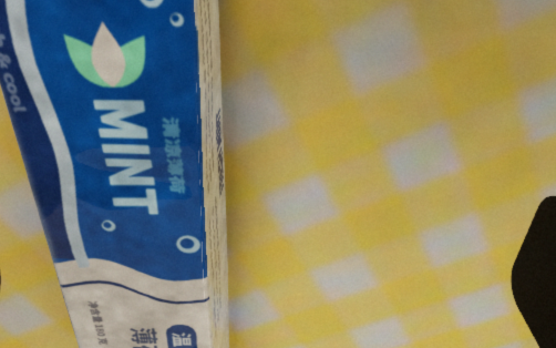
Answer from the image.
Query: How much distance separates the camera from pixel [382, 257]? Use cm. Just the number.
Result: 23.8
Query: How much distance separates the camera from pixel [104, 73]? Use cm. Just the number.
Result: 12.7
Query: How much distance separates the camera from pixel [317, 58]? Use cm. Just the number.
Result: 17.5
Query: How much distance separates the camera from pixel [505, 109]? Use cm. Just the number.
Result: 19.1
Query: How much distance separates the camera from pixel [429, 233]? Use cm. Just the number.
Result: 22.9
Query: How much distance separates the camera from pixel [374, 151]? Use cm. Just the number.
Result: 20.0
